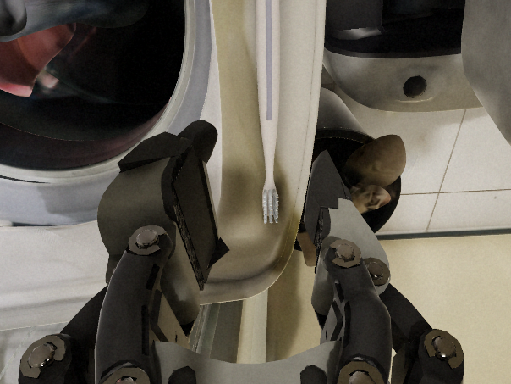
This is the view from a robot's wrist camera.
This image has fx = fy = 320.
The off-center distance of the surface at x=246, y=131 from the gripper centerline is 16mm to the left.
To grasp the surface at x=285, y=236, the jaws have to slide right.
The white toothbrush at x=267, y=128 sits 87mm from the gripper's fingertips.
